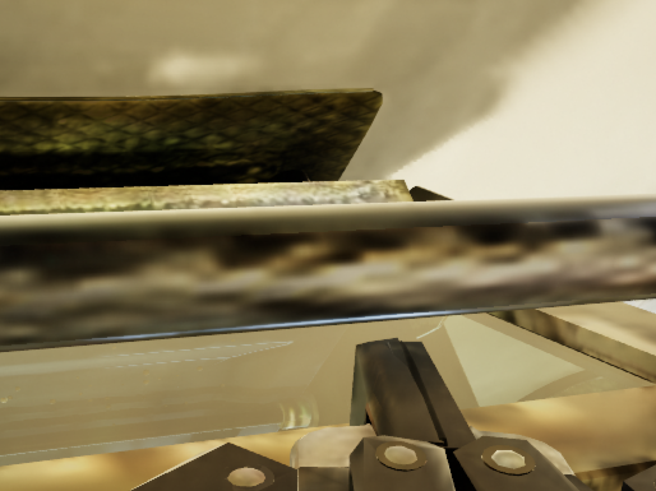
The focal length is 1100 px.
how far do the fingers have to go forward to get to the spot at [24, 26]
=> 182 millimeters
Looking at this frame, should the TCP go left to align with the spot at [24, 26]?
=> yes
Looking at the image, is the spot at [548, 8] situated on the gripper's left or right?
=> right
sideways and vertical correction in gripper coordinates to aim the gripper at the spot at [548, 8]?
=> right: 98 millimeters, up: 38 millimeters
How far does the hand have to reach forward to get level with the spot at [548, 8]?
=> 240 millimeters
